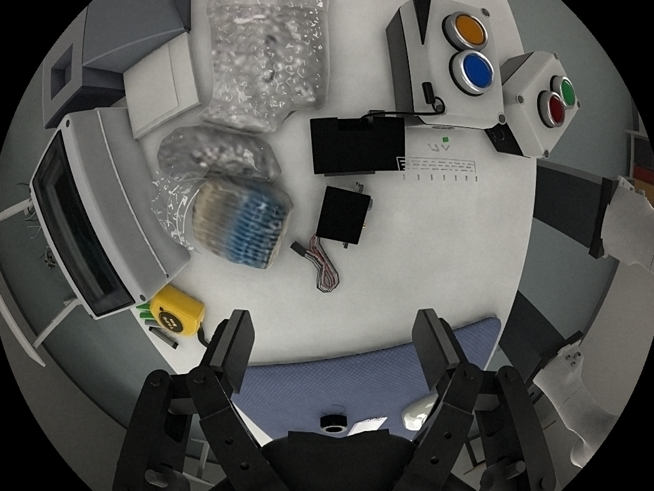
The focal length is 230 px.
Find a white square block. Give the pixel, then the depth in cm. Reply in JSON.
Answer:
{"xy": [172, 71], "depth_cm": 13.7}

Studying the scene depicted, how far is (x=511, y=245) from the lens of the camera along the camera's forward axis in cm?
23.0

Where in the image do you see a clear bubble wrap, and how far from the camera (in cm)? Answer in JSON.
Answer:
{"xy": [267, 54], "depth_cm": 12.8}

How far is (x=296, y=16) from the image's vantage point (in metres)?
0.119

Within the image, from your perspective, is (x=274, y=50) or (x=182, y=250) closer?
(x=274, y=50)

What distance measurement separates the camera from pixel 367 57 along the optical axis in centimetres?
15.1

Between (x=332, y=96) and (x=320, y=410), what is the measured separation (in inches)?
16.51

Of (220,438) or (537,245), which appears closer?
(220,438)

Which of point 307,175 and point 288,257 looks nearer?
point 307,175

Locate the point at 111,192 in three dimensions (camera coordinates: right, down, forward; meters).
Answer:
(-0.176, -0.043, 0.130)

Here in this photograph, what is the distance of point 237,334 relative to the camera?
0.092m

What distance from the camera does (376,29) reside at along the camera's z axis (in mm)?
139

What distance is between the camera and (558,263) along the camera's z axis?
1118mm

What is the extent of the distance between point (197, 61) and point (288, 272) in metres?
0.229

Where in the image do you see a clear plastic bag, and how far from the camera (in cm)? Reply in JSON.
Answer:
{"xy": [188, 144], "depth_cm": 16.1}

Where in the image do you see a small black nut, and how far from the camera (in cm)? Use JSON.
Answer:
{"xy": [327, 422], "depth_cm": 30.5}

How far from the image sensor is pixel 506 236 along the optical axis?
8.84 inches

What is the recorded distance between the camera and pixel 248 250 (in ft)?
0.625

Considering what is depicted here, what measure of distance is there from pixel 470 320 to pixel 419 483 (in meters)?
0.309

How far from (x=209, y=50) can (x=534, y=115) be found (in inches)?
10.97

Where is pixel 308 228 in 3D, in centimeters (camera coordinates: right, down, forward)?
(-1.7, -1.6, 21.5)

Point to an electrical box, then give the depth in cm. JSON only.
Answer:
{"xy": [100, 169], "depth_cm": 11.9}

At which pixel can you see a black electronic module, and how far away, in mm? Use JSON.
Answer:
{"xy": [365, 149], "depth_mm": 158}
